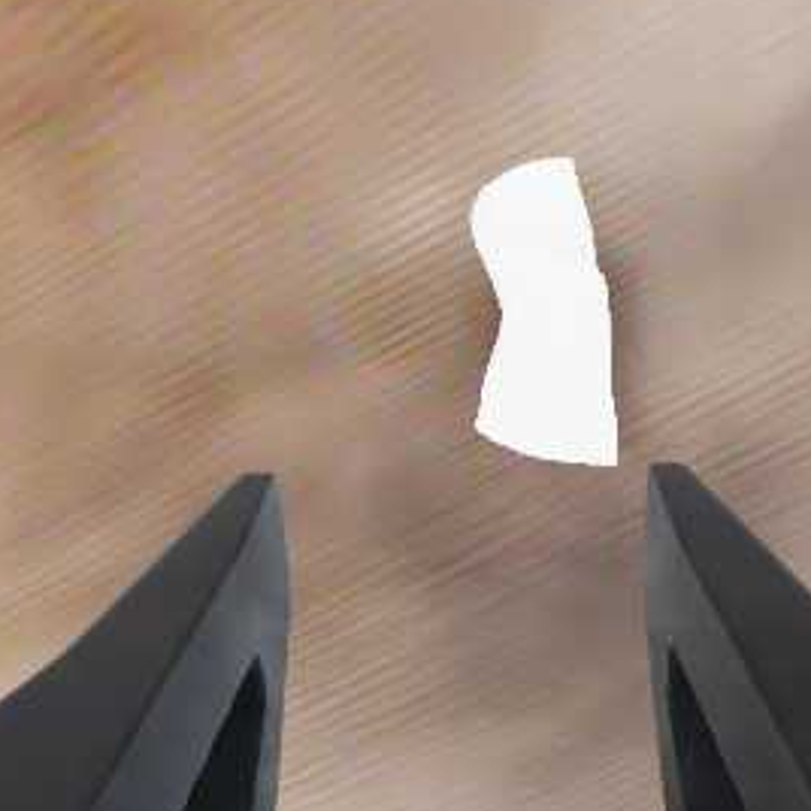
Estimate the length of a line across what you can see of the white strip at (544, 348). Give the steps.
True size ≈ 2.8 cm
Edge pixels: (542, 160), (546, 459)
Apparent size = √((546 - 542)² + (459 - 160)²) = 299 px
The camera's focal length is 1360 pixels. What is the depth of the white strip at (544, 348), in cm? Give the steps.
Depth = focal length × true size / apparent size = 1360 × 2.8 / 299 = 12.7 cm
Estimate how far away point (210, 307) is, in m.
0.13
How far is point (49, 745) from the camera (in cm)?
6.9
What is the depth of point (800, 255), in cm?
12.7
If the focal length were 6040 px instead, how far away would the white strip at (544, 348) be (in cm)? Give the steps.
Depth = focal length × true size / apparent size = 6040 × 2.8 / 299 = 56.6 cm
